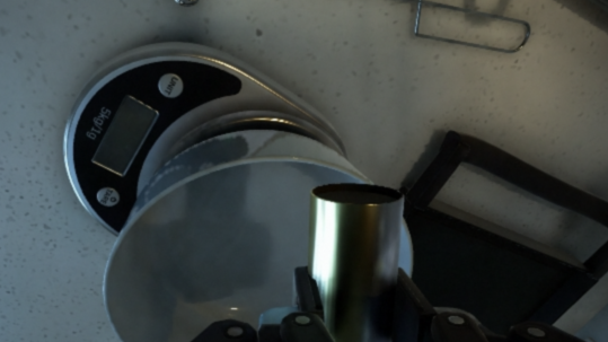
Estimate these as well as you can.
distance from fingertips to the wire whisk near (495,16)? Roughly is fine. Reply in plain English. Answer: 24 centimetres, roughly.
